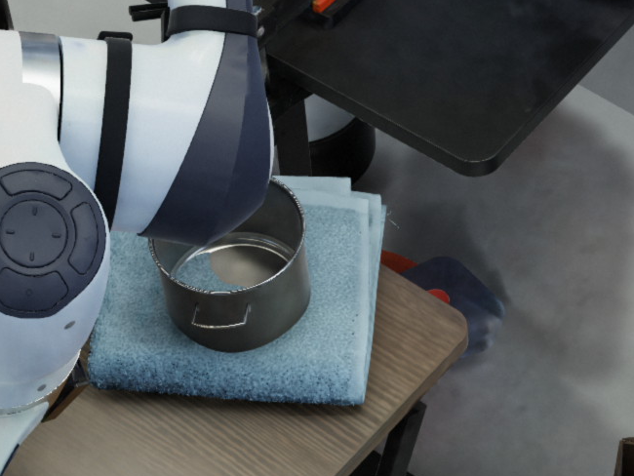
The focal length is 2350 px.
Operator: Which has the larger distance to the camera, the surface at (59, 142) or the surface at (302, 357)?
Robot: surface at (302, 357)
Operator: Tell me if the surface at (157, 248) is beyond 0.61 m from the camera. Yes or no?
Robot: yes
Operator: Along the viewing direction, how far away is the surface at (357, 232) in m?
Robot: 1.50
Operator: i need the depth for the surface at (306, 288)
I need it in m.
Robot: 1.44
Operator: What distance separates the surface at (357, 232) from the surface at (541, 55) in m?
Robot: 0.18
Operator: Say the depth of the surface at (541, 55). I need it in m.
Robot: 1.57
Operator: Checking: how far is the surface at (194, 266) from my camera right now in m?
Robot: 1.48
